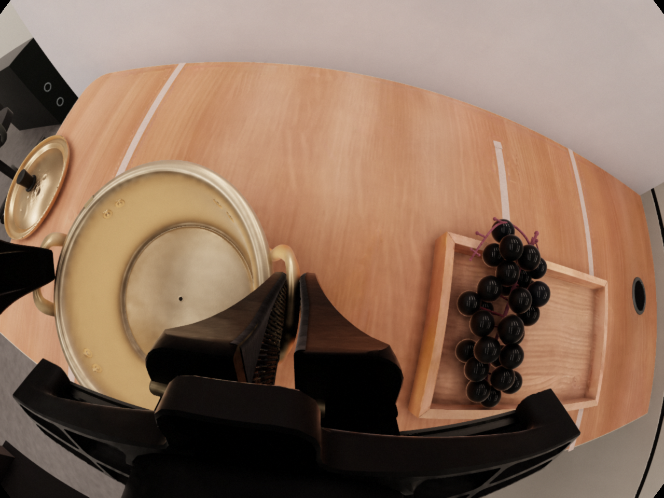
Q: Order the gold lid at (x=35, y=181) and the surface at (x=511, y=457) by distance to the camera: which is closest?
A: the surface at (x=511, y=457)
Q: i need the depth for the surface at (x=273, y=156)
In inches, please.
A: 10.6 in
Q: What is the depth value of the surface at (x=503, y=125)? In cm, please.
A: 31.3 cm
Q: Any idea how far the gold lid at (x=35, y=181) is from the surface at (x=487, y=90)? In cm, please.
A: 63.7 cm
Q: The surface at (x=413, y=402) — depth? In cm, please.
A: 20.6 cm
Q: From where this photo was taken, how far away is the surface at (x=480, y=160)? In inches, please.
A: 11.4 in
